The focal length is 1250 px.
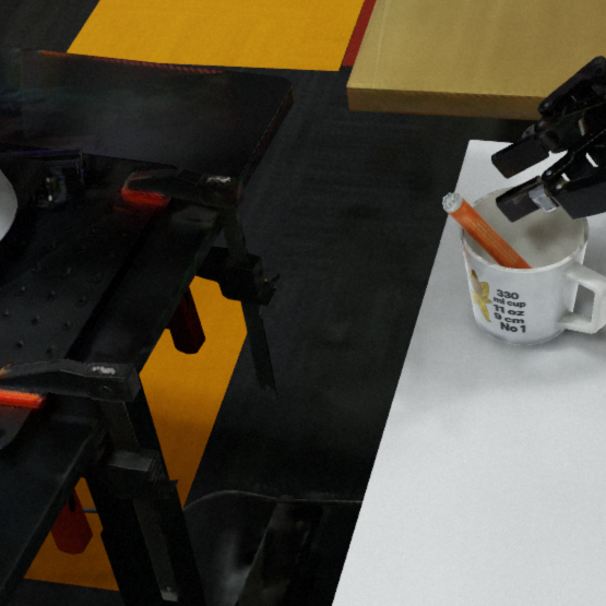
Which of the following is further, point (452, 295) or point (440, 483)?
point (452, 295)

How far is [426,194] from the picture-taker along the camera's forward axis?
7.213ft

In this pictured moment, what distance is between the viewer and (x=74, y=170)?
1.007 m

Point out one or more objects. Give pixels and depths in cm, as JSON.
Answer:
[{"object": "orange marker", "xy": [503, 256], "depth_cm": 93.0}]

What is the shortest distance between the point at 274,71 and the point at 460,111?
4.481ft

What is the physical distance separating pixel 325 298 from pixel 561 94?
1172 millimetres

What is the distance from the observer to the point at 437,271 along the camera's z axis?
1.022 meters

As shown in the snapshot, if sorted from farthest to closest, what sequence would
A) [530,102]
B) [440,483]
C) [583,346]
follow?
[530,102] → [583,346] → [440,483]

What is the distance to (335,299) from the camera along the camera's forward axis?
80.28 inches

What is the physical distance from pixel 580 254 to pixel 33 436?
1.330 feet

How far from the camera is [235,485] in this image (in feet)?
5.896

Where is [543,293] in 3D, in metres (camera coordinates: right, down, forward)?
(0.175, -0.007, 0.903)

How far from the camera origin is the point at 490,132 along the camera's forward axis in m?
2.303

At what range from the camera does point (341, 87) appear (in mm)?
2459

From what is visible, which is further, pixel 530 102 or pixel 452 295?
pixel 530 102

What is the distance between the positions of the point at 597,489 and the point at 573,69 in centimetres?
49.9

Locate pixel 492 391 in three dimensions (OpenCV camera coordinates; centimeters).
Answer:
(14.1, 6.6, 92.5)

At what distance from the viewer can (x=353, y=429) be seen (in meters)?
1.843
